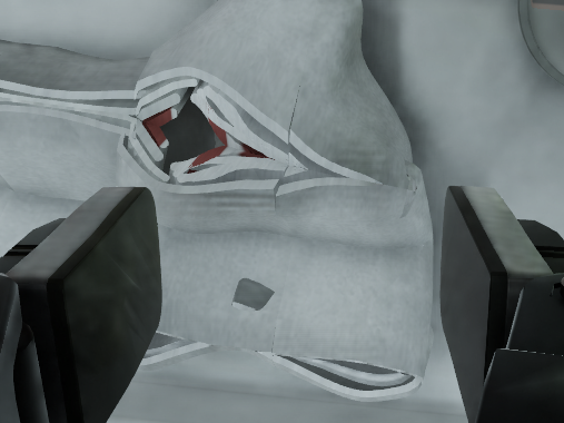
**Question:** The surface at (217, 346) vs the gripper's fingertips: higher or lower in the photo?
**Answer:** Lower

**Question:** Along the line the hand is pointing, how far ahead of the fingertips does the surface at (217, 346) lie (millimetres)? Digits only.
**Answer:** 63

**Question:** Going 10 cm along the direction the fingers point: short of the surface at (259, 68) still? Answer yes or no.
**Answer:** No

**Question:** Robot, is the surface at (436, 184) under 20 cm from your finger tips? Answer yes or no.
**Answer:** Yes

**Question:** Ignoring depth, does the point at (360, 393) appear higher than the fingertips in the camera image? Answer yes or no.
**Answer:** No

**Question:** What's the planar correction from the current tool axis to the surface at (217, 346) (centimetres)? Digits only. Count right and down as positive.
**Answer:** [-2.5, 4.8]

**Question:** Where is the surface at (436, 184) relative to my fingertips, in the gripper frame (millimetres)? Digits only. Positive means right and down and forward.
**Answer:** [31, 16, 95]

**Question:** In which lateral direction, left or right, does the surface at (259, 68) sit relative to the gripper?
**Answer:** left

